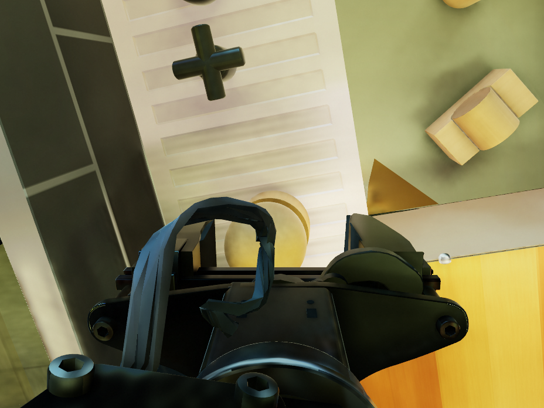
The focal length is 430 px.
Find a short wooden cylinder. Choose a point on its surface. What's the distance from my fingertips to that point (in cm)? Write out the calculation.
Where the fingertips would meet: at (281, 243), depth ≈ 17.9 cm
Short wooden cylinder: at (484, 107), depth ≈ 26.2 cm
Forward = object depth − fingertip depth = 26.2 − 17.9 = 8.3 cm
Right of the fingertips ≈ 12.4 cm
Down from the fingertips ≈ -7.4 cm
Straight-line distance = √(forward² + right² + down²) = √(8.3² + 12.4² + (-7.4)²) = 16.7 cm
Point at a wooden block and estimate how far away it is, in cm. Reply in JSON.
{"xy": [507, 80], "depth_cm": 26.9}
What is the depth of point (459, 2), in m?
0.27
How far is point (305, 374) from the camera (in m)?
0.07
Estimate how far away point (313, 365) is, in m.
0.07
